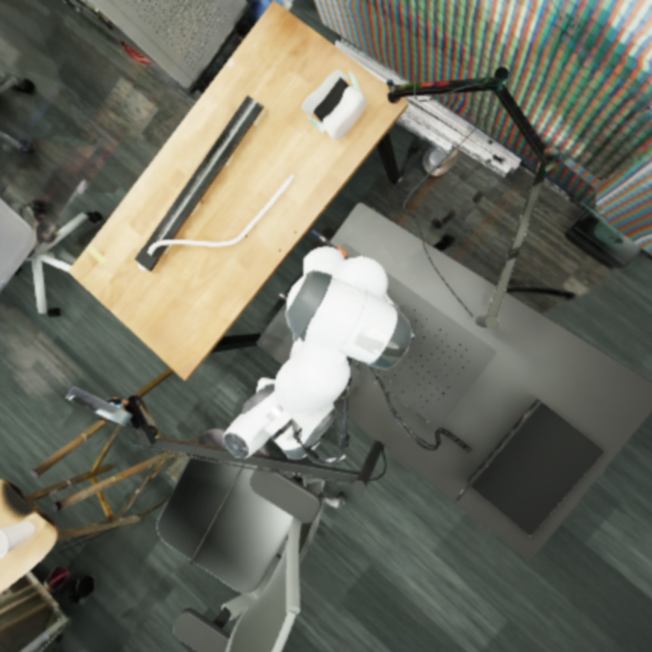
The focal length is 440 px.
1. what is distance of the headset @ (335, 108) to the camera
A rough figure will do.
4 ft.
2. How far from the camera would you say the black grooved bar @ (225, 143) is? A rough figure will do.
5 ft.
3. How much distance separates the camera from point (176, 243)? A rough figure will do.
5 ft.
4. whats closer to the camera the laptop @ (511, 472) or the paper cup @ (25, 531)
The laptop.
